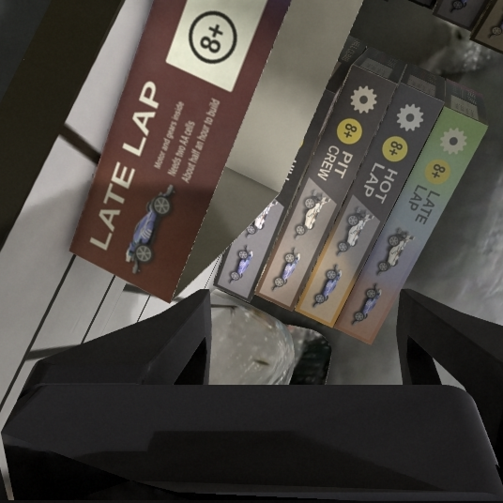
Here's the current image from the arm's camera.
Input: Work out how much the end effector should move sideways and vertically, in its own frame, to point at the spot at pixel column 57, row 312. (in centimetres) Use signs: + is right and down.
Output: (-9.1, 4.5)
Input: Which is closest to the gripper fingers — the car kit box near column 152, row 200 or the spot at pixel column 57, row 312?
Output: car kit box near column 152, row 200
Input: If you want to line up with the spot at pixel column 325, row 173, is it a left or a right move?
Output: right
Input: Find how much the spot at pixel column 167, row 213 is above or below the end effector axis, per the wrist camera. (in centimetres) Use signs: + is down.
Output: -0.3
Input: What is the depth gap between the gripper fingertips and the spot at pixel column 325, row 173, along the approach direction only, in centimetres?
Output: 40.6
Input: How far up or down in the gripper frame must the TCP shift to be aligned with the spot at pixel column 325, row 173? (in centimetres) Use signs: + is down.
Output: 12.1
